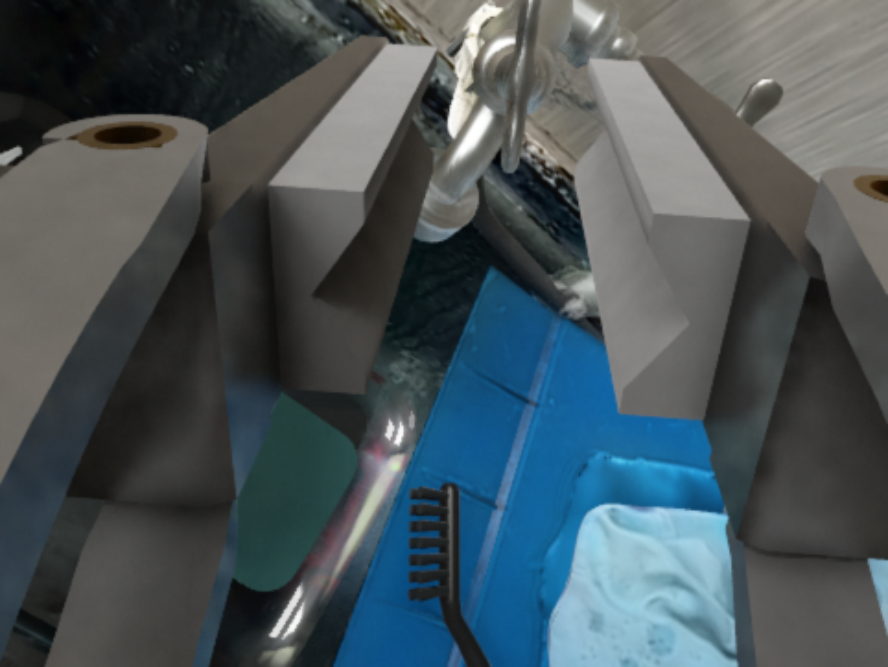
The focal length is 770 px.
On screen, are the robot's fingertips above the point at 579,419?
Yes.
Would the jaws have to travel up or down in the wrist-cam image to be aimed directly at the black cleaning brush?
down
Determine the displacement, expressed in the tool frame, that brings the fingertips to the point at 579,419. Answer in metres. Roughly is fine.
0.03 to the right, 0.18 down, 0.16 forward
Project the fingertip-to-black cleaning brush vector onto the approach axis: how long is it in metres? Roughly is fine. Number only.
0.09
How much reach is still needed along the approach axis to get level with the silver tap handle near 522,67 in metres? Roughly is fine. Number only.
0.03
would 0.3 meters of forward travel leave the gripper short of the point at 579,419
No.
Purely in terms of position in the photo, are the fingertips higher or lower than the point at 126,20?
Lower.
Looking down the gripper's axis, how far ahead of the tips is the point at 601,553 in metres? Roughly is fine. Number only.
0.09
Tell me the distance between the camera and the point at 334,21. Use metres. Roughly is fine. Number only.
0.40
